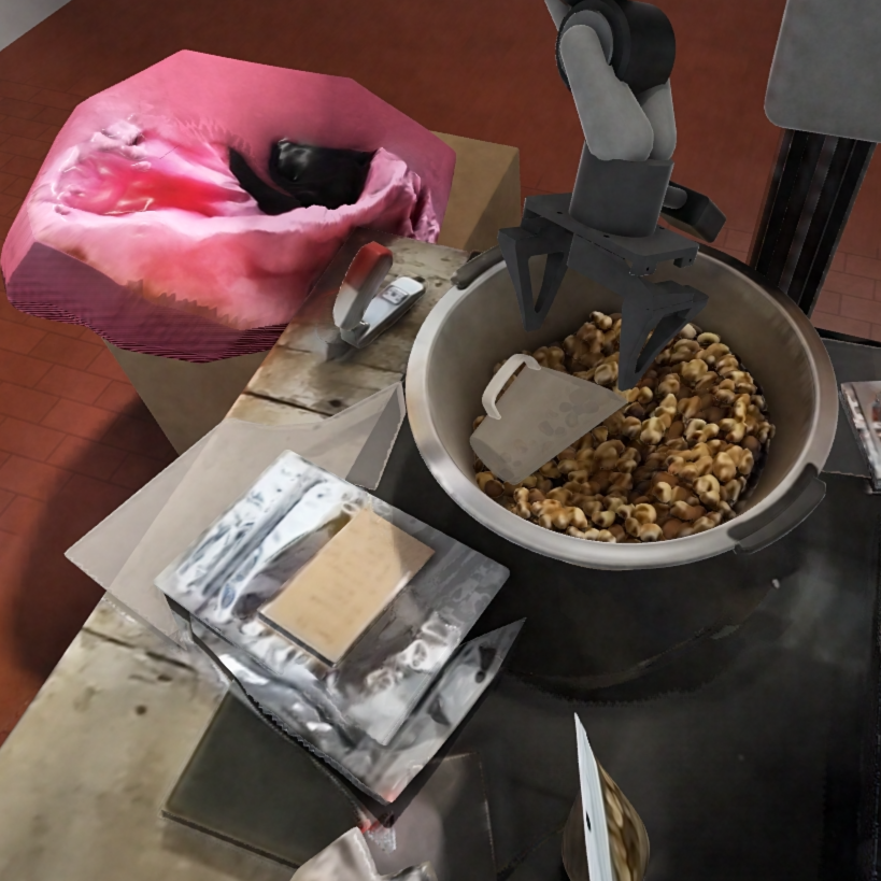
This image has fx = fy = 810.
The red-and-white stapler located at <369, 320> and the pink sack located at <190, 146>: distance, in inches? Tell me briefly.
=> approx 10.4in
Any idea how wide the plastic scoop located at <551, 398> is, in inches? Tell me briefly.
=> roughly 3.6in
